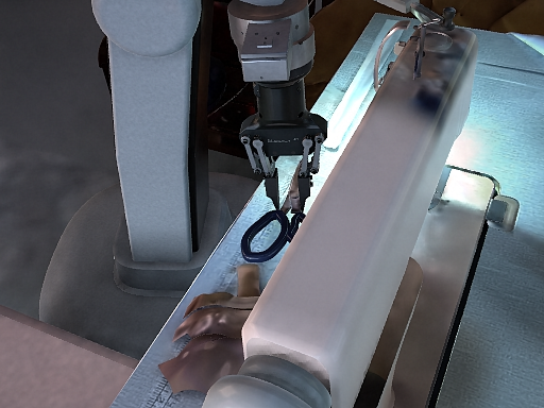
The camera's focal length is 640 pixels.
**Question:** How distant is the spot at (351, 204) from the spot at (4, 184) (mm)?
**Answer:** Roughly 1707 millimeters.

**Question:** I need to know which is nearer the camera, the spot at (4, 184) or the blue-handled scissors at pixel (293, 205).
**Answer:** The blue-handled scissors at pixel (293, 205).

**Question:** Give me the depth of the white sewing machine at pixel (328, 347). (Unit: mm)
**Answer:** Roughly 411 millimeters.

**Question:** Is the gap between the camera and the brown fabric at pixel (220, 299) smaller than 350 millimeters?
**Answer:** No.

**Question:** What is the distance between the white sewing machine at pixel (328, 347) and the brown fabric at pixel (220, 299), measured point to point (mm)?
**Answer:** Roughly 313 millimeters.

